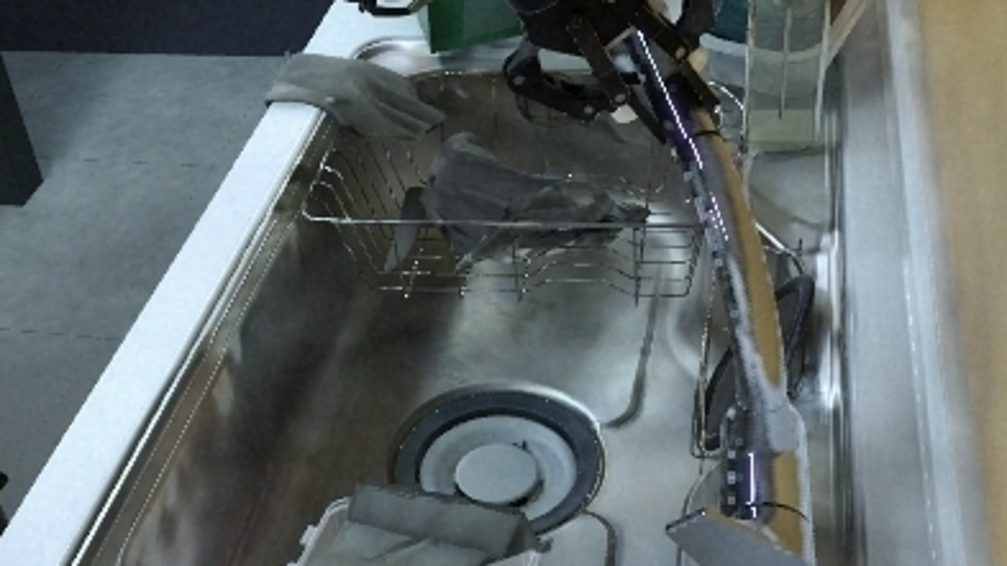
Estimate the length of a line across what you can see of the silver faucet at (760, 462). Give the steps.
Physical span ~ 4.9 cm
Edge pixels: (720, 462), (807, 462)
Span in pixels = 807 - 720 = 87 px
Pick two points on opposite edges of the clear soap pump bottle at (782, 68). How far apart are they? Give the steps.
Physical span ~ 6.6 cm
Edge pixels: (746, 67), (824, 71)
Span in pixels = sqrt((824 - 746)**2 + (71 - 67)**2) = 78 px
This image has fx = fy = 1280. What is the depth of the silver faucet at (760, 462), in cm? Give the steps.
Distance = focal length * physical span / span in pixels = 1280 * 4.9 / 87 = 72.1 cm
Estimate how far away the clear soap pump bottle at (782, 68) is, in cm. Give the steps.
Distance = focal length * physical span / span in pixels = 1280 * 6.6 / 78 = 108.3 cm
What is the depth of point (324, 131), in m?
1.278
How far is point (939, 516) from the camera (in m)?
0.793
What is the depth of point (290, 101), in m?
1.304
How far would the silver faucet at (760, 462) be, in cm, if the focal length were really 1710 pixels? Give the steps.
Distance = focal length * physical span / span in pixels = 1710 * 4.9 / 87 = 96.3 cm
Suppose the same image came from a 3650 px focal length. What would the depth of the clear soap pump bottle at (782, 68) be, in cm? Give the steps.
Distance = focal length * physical span / span in pixels = 3650 * 6.6 / 78 = 308.8 cm
